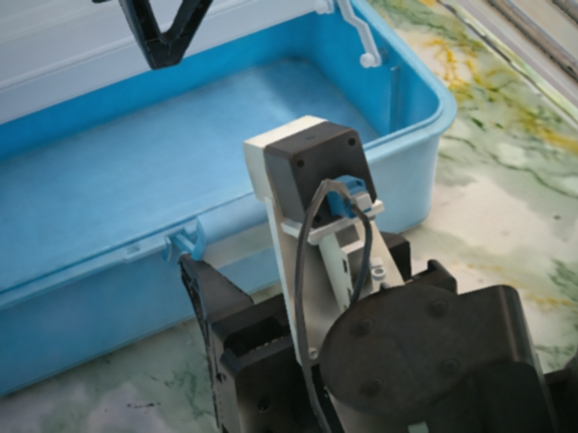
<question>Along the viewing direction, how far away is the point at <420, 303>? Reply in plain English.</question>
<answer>Maybe 67.4 centimetres.</answer>
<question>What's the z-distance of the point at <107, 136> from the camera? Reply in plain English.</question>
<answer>Around 100.2 centimetres.</answer>
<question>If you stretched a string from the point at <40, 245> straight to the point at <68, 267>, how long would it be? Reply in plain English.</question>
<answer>That's roughly 10.7 centimetres.</answer>
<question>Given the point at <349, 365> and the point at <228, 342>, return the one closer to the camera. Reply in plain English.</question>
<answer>Looks like the point at <349, 365>.</answer>
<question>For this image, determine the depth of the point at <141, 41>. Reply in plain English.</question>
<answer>That's 79.6 centimetres.</answer>
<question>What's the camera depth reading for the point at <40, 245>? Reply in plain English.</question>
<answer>It's 94.9 centimetres away.</answer>
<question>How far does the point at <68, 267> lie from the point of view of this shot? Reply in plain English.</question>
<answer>About 84.5 centimetres.</answer>
